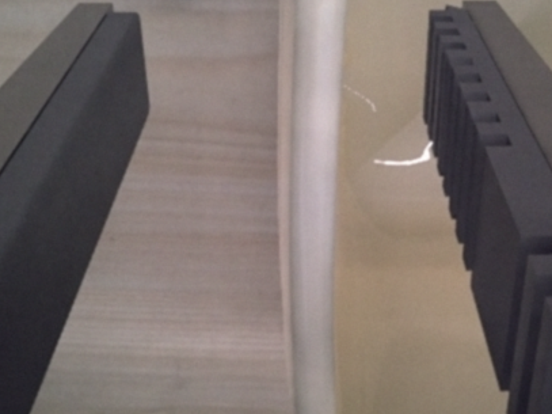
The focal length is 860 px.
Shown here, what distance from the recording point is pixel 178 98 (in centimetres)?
29.5

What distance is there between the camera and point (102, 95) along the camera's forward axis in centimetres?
7.4

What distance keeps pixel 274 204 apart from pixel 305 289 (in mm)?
160

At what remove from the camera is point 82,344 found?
33.7 cm

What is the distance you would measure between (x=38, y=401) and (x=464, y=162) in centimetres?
31.2

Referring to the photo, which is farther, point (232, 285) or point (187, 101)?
point (232, 285)

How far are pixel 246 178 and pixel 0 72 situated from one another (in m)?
0.09

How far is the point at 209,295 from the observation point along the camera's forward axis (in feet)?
1.08

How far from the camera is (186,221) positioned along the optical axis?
1.034 feet

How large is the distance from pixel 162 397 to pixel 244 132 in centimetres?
11.9

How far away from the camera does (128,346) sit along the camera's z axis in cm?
33.8

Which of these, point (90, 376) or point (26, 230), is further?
point (90, 376)

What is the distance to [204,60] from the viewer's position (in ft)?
0.95

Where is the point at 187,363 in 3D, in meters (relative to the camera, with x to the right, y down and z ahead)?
(-0.035, 0.062, 0.342)

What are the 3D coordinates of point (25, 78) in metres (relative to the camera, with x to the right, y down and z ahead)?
(-0.021, -0.011, 0.073)

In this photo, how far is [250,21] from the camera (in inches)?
11.16

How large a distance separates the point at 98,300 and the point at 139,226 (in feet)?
0.12

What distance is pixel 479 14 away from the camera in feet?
0.28

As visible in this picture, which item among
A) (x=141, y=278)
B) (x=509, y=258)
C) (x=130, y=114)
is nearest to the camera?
(x=509, y=258)

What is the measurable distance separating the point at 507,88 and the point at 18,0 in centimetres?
24.0

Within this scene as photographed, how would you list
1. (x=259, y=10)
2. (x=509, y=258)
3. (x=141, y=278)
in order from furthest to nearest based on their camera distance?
(x=141, y=278), (x=259, y=10), (x=509, y=258)

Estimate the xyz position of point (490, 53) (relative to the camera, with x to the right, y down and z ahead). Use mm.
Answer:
(19, -14, 76)

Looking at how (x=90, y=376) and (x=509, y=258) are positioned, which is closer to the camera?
(x=509, y=258)
